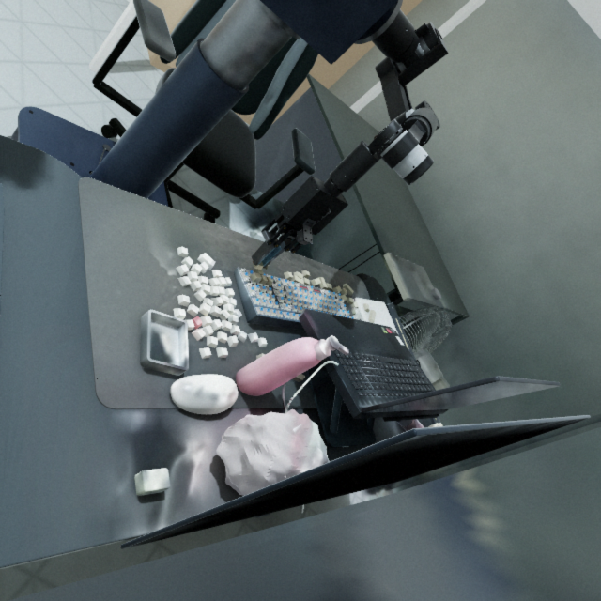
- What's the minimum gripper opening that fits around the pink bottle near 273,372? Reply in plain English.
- Width-wise, the pink bottle near 273,372 comes in at 6.0 centimetres.
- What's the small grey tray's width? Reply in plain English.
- The small grey tray measures 7.8 centimetres across.
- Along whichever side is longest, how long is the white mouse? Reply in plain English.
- The maximum extent of the white mouse is roughly 11.4 centimetres.
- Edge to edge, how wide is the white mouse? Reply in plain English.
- The white mouse is roughly 6.2 centimetres across.
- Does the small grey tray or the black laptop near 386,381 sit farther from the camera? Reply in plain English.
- Out of the small grey tray and the black laptop near 386,381, the one further from the camera is the black laptop.
